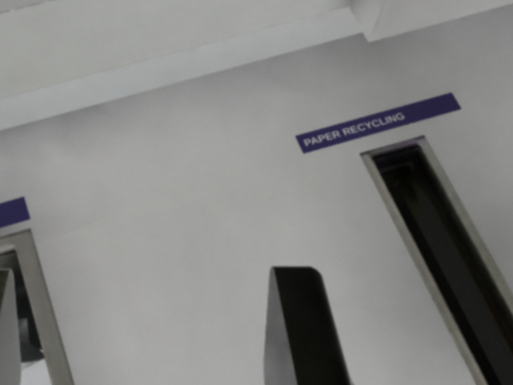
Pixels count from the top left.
Operator: For the spot at pixel (405, 25), what's the left/right correction for the gripper?
a: right: 104 mm
b: left: 104 mm
Robot: a
Operator: If the end effector travels 100 mm straight along where it's pointed, does it stop short of the spot at pixel (405, 25)?
a: Yes
b: No
Robot: a
